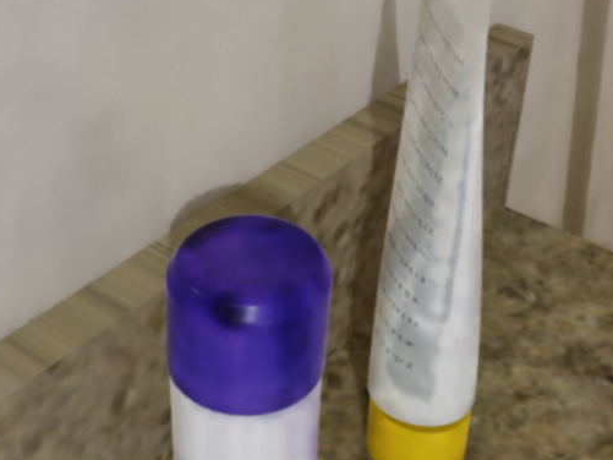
What depth would a depth sensor at the camera report for the white tube at (434, 346)? Use centimeters. No need to be exact. Spell it out. thirty-one centimetres
What depth would a depth sensor at the camera report for pixel (322, 54)? Use centimeters. No need to be exact. Spell it out. thirty-four centimetres
What depth would a depth sensor at the camera report for pixel (387, 44)? Use centimeters. No need to be exact. Spell it out. thirty-seven centimetres
What depth would a depth sensor at the camera report for pixel (607, 5)? Use centimeters. No need to be exact. Spell it out. fifty-two centimetres
